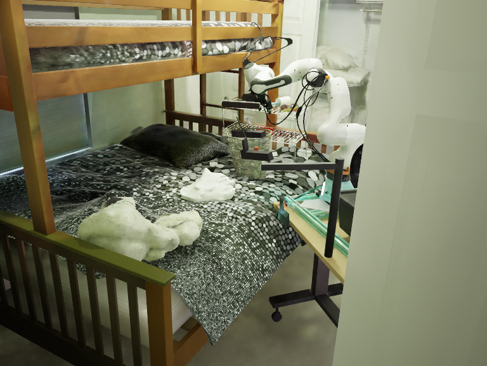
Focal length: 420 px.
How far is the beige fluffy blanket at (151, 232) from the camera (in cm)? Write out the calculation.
Actual size ≈ 42.2 cm
Opposite edges: (85, 218), (193, 241)
Size in the image = sqrt((193 - 85)^2 + (241 - 218)^2) = 110 px
Depth = focal length * actual size / size in the image = 420 * 42.2 / 110 = 161.1 cm
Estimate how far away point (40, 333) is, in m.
1.838
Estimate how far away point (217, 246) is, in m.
1.882
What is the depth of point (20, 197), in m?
2.231
